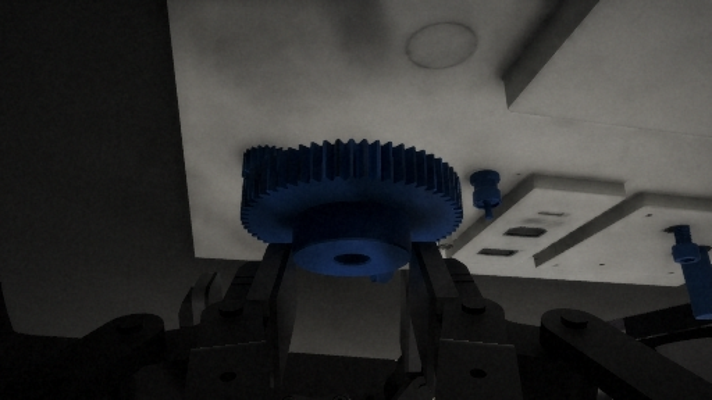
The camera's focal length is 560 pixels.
camera to the small blue bolt located at (x=683, y=252) distance pls
Answer in inches. Round it. Answer: About 12 inches.
Which of the surface at (x=143, y=207) and the large blue gear located at (x=306, y=193) is the camera farther from? Answer: The surface at (x=143, y=207).
Let me know the depth of the surface at (x=310, y=236). Answer in inches. Round it. Answer: About 6 inches.
distance camera the surface at (x=371, y=165)
Answer in inches. Round it. Answer: About 5 inches.
Does the surface at (x=277, y=149) lie beyond 20 inches of the camera? Answer: No.
